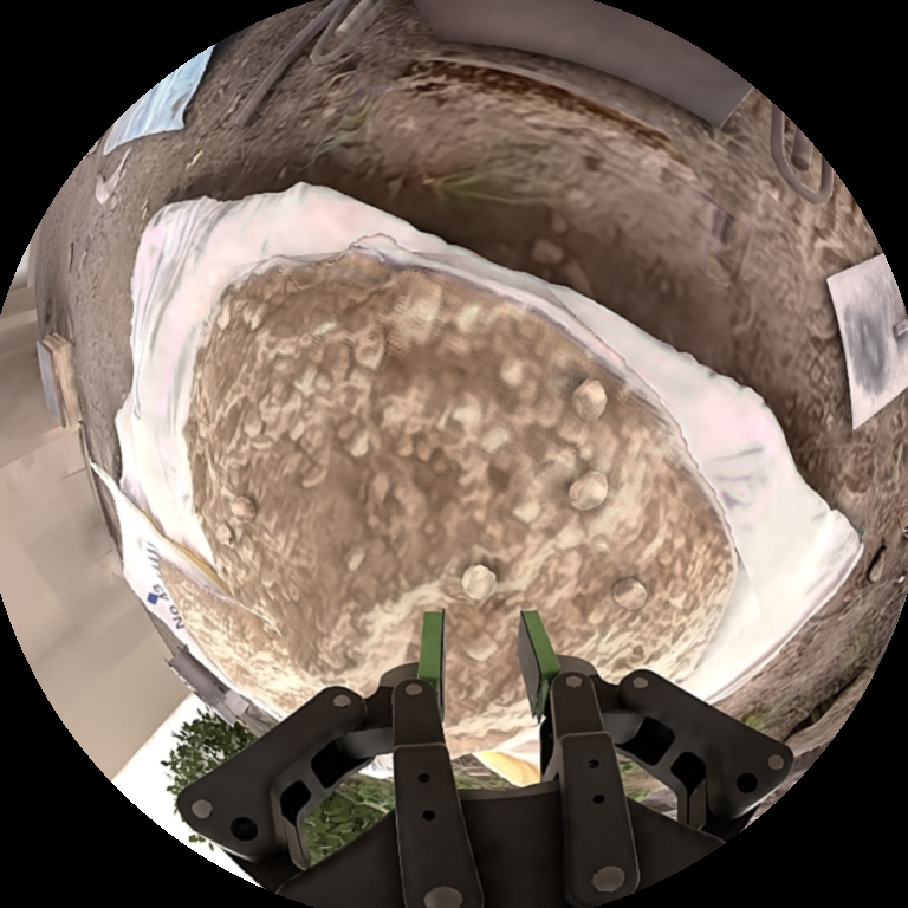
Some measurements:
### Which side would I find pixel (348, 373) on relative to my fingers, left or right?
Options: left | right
left

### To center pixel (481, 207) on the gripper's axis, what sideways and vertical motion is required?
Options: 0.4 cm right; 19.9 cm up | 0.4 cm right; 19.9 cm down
0.4 cm right; 19.9 cm up

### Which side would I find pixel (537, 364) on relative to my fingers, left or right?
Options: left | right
right

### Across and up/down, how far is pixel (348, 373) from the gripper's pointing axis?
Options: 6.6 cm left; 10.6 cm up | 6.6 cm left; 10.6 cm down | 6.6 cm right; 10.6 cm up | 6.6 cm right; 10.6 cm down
6.6 cm left; 10.6 cm up

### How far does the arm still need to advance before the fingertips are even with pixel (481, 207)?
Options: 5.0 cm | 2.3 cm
5.0 cm

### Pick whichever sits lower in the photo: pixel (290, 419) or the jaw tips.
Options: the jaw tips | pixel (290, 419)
the jaw tips

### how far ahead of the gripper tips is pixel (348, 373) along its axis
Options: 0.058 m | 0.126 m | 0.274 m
0.058 m

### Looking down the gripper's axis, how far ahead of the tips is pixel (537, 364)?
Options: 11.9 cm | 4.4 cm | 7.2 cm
4.4 cm

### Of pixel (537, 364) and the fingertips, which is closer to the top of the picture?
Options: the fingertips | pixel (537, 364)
pixel (537, 364)

